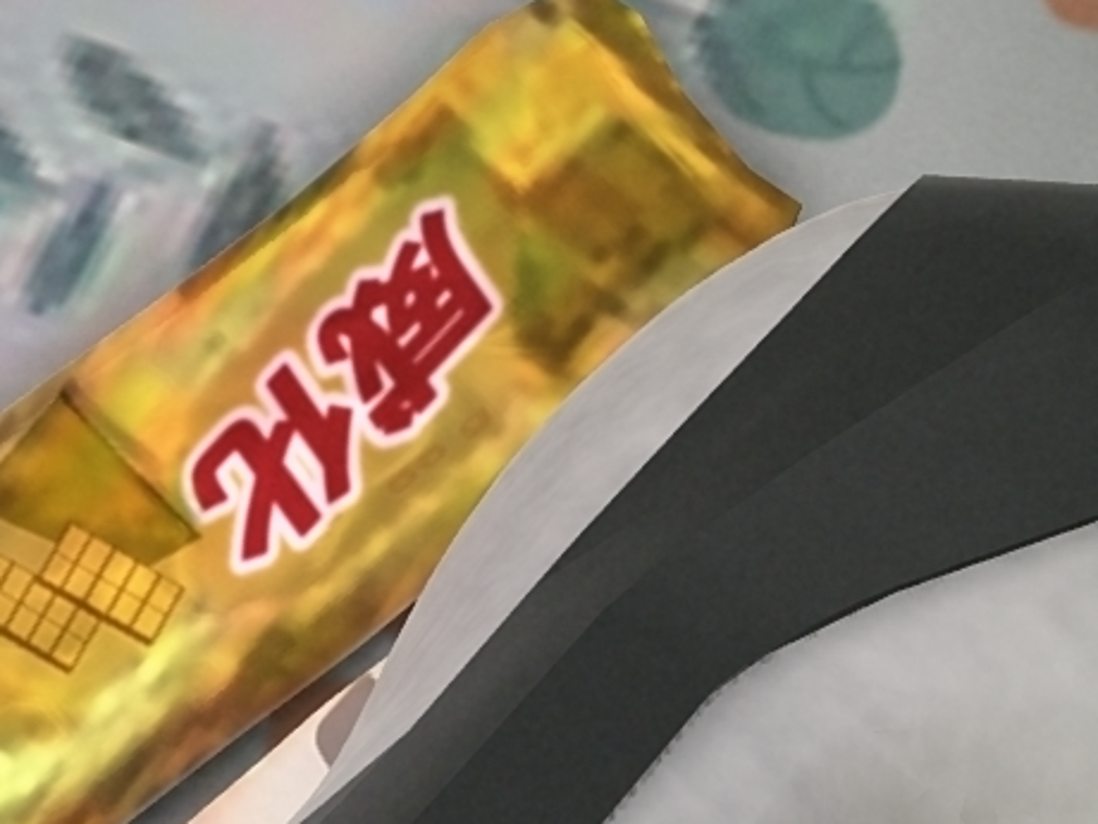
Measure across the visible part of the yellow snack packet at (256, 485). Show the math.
True size ~ 6.6 cm
Endpoints: (128, 322), (374, 635)
Size in pixels = sqrt((374 - 128)**2 + (635 - 322)**2) = 398 px
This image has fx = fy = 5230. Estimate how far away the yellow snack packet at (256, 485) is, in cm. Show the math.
Depth = focal length * true size / size in pixels = 5230 * 6.6 / 398 = 86.7 cm
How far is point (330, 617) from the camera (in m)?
0.843
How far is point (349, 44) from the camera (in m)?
0.900
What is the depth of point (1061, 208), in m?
0.430
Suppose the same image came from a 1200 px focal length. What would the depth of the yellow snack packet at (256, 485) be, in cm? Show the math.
Depth = focal length * true size / size in pixels = 1200 * 6.6 / 398 = 19.9 cm
